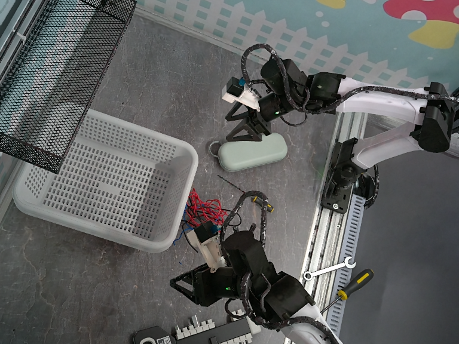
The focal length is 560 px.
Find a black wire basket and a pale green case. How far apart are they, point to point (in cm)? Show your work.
Black wire basket: pixel (4, 150), depth ~ 97.7 cm
Pale green case: pixel (248, 159), depth ~ 143.1 cm
Offset in the image plane ~ 44.2 cm
Depth offset = 143.1 - 97.7 = 45.4 cm
Straight-line distance = sqrt(offset in the image plane**2 + depth offset**2) = sqrt(44.2**2 + 45.4**2) = 63.4 cm
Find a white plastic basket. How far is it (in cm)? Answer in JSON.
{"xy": [178, 162], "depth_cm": 134.8}
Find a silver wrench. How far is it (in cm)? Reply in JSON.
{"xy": [340, 264], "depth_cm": 142.0}
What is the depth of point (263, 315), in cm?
92.2
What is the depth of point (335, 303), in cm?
138.6
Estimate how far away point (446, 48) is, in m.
1.42
